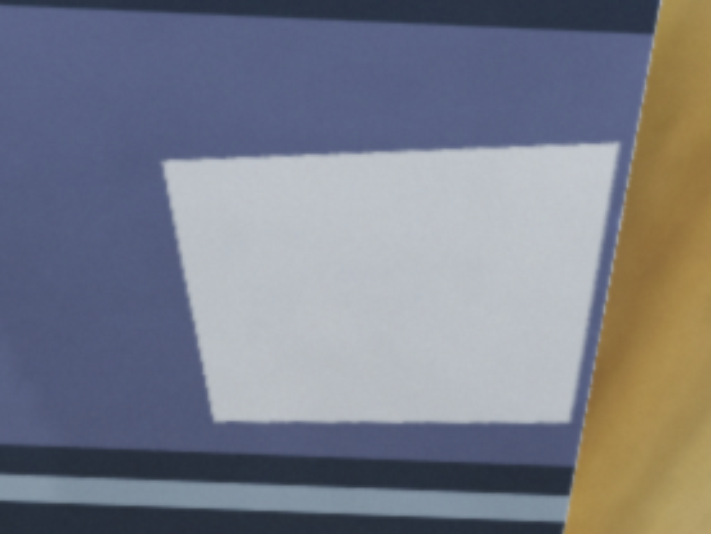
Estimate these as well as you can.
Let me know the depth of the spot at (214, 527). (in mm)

223mm.

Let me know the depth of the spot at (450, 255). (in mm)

202mm.

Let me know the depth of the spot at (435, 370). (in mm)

210mm.

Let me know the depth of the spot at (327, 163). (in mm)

195mm.

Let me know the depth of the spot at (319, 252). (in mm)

201mm.

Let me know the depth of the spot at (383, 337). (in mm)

207mm.

